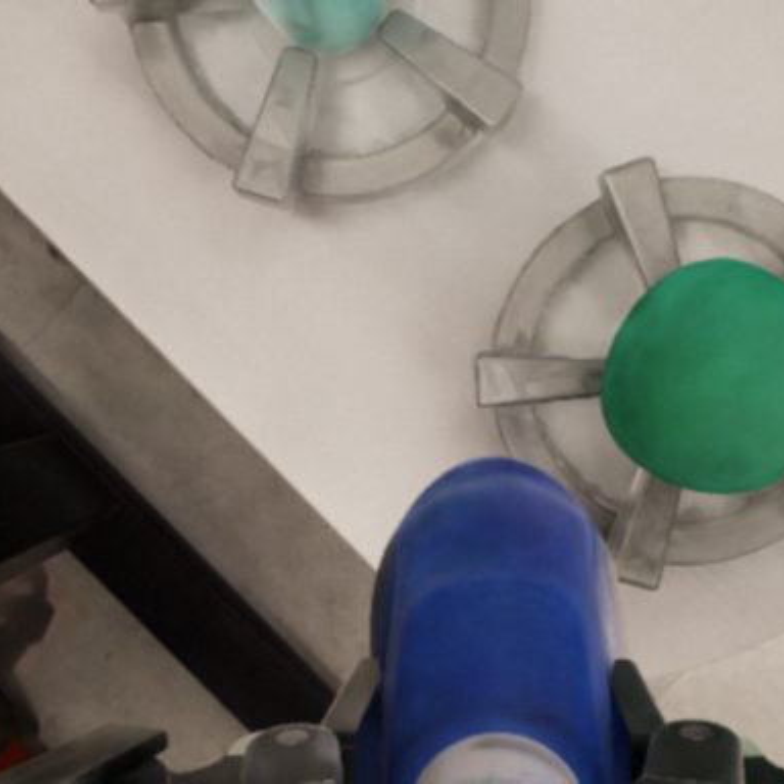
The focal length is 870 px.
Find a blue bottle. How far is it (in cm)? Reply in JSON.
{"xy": [505, 615], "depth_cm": 12.7}
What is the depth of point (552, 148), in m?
0.30
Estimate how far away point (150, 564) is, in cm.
71.8
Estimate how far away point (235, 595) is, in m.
0.74
